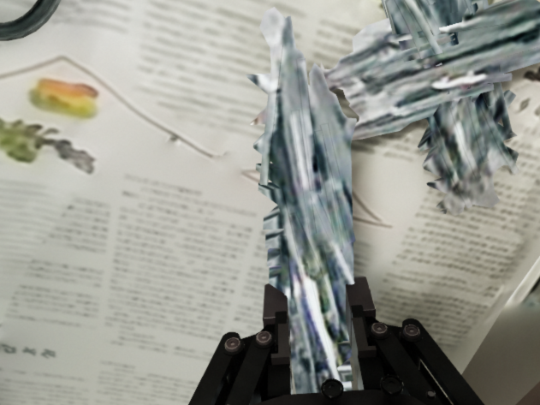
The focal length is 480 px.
How much is the distance from the spot at (32, 21) to the spot at (335, 192)?
(A) 8.1 inches
(B) 4.6 inches
Answer: B
Say the depth of the spot at (295, 360).
(A) 11.1 inches
(B) 7.2 inches
Answer: B
How far back from the lens is the spot at (32, 21)?
(A) 22.1 inches
(B) 11.9 inches
(C) 41.1 inches
(D) 6.4 inches
Answer: D
For my depth test, please say which of the spot at (463, 207) and the spot at (335, 192) is the farther object.
(A) the spot at (335, 192)
(B) the spot at (463, 207)
Answer: B
Which has the larger distance to the camera, the spot at (315, 139) or the spot at (293, 307)?
(A) the spot at (293, 307)
(B) the spot at (315, 139)
Answer: A
Estimate the camera's range to the spot at (412, 374).
(A) 10.8 inches
(B) 5.4 inches
(C) 3.8 inches
(D) 7.6 inches
Answer: B
